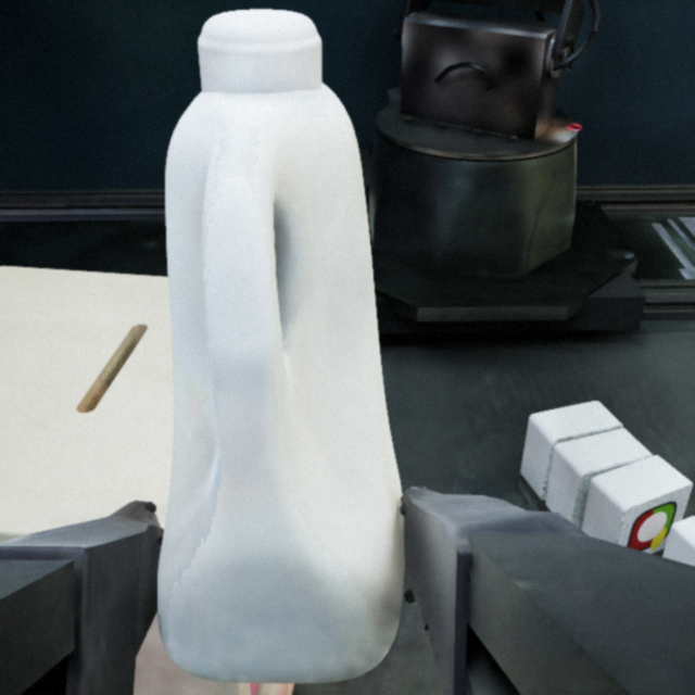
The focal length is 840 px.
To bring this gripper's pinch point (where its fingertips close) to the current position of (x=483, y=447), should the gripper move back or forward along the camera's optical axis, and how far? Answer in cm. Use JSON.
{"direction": "forward", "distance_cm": 31.6}

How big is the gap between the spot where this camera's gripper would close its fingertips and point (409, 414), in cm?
34.3

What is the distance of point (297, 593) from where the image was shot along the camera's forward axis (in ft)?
0.278

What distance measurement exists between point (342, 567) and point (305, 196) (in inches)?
1.47

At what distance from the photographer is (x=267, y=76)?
8.0cm

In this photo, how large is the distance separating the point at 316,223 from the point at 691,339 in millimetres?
483

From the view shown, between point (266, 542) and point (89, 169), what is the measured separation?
26.82 inches

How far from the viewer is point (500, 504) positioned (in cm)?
9.2

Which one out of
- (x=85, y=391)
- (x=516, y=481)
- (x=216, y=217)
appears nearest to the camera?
(x=216, y=217)

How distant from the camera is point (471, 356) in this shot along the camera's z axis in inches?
19.62

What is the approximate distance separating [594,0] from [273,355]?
45.4 cm

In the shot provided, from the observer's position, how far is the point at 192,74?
0.663 m

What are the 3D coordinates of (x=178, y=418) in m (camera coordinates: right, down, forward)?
(-0.019, 0.008, 0.096)

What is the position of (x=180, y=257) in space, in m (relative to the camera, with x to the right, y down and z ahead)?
(-0.017, -0.009, 0.087)

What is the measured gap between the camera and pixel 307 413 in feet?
0.288

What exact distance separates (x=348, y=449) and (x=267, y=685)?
229 millimetres

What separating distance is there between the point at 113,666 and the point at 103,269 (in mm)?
542

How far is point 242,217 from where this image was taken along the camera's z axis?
0.068 meters

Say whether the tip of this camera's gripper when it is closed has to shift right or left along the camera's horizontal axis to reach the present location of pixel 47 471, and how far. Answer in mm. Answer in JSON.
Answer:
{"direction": "left", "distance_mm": 79}

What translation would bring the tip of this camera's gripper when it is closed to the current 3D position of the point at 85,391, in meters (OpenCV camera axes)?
(-0.078, -0.008, 0.166)

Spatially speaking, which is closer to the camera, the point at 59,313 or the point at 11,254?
the point at 59,313

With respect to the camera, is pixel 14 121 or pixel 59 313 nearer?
pixel 59 313

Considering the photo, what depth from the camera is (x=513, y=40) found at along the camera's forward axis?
46.3 cm

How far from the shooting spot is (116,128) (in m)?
0.691

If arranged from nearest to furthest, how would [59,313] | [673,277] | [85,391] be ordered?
[85,391]
[59,313]
[673,277]

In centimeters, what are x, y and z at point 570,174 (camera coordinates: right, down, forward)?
(13.3, -10.4, 50.0)

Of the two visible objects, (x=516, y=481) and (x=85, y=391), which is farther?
(x=516, y=481)
